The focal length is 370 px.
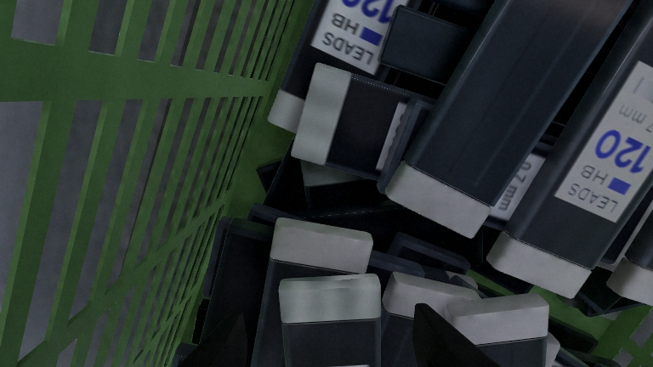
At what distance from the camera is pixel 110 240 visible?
0.247 ft

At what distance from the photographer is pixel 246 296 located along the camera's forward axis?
0.431 ft

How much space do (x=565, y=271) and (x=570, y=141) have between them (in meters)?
0.044

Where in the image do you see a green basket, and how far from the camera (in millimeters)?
(20, 72), 40 millimeters

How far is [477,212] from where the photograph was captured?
0.382 ft

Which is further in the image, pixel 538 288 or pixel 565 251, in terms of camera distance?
pixel 538 288

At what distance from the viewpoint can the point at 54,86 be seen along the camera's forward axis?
0.045m

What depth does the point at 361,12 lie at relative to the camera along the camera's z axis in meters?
0.120

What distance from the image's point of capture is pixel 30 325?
0.654 feet

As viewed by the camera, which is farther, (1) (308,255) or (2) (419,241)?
(2) (419,241)

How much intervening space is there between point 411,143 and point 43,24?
0.161 metres

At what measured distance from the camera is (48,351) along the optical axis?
0.070 metres

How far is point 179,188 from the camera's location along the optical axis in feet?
0.590

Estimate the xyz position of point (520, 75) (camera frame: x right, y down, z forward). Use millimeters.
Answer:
(55, -30, 105)

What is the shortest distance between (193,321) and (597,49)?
0.674ft

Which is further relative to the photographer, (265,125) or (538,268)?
(265,125)

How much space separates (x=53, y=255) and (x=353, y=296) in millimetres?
163

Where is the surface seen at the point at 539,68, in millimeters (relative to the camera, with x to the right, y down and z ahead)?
(60, -32, 104)
